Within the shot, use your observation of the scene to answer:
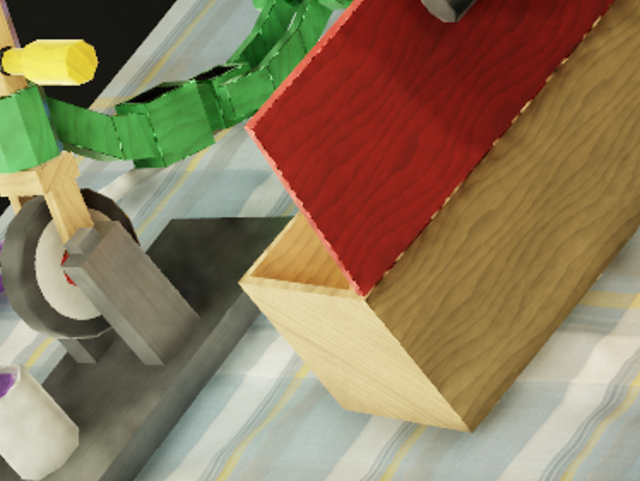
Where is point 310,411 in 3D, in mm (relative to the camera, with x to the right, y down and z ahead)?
(-3, 61, 1419)

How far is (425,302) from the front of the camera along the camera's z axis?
4.356ft

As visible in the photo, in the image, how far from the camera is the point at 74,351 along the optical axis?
1526mm

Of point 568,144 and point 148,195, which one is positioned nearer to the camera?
point 568,144

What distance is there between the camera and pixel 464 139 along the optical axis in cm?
132.7

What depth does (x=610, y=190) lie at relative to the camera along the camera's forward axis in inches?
53.84

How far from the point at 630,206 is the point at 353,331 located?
4.31 inches

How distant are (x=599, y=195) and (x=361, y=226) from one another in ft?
0.338

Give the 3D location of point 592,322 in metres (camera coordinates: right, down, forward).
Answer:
(0.093, 0.028, 1.350)

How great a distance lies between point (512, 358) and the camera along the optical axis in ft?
4.427

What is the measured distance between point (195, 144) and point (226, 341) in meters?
0.083

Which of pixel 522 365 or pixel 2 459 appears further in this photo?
pixel 2 459

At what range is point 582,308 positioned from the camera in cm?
135.9

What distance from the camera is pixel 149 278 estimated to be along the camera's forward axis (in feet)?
4.865

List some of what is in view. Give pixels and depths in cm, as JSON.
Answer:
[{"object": "stand", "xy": [33, 454], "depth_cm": 147.4}, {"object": "box", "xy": [418, 112], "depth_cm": 131.0}, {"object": "yellow stemmed cylinder", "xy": [81, 69], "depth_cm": 143.6}]

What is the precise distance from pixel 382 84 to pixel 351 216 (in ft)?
0.145

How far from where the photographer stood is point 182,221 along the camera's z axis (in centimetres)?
156.8
